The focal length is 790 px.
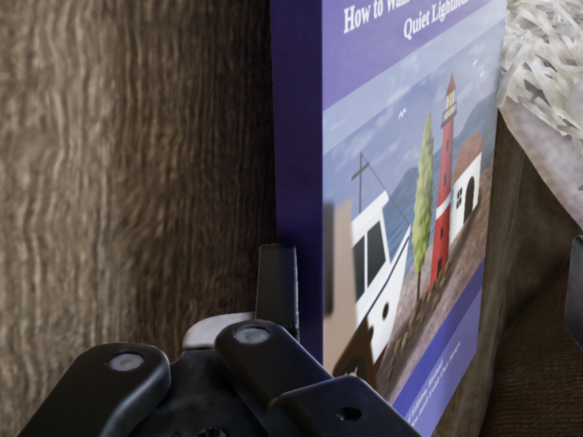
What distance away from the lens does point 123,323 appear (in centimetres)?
15.8

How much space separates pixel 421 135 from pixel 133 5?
0.312 feet

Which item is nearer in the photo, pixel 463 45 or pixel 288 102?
pixel 288 102

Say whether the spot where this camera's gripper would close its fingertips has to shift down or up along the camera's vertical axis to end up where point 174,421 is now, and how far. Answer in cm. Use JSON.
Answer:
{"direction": "down", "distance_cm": 1.7}

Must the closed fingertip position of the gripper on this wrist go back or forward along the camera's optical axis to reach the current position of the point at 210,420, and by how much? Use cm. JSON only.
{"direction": "back", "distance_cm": 5.5}

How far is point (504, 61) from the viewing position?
0.282m

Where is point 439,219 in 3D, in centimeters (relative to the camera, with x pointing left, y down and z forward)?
(-4.6, 0.0, 24.4)

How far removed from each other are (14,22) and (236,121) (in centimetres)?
6.4

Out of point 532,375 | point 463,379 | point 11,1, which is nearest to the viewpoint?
point 11,1

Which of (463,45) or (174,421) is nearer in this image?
(174,421)

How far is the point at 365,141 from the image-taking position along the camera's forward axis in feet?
0.569

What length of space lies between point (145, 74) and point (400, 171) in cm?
7.7

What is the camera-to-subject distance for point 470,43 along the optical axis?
24.1cm

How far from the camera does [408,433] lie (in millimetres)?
90

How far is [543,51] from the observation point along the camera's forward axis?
27.5cm

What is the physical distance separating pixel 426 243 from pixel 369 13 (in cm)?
9.1

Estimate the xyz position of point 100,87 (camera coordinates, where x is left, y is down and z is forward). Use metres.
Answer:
(0.033, -0.023, 0.138)

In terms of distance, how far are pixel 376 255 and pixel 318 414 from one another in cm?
10.2

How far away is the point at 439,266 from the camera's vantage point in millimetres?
254

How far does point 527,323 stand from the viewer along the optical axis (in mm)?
494

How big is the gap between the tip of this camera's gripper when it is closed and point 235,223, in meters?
0.045

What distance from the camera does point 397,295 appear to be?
0.217 meters

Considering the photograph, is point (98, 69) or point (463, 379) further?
point (463, 379)

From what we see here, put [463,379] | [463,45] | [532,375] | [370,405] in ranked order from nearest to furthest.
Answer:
[370,405]
[463,45]
[463,379]
[532,375]

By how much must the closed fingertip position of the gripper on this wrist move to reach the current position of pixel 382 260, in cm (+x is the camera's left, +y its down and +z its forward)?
(0.7, -0.1, 2.7)

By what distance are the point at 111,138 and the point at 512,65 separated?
18.1 centimetres

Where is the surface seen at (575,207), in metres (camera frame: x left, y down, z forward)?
(-0.108, -0.004, 0.302)
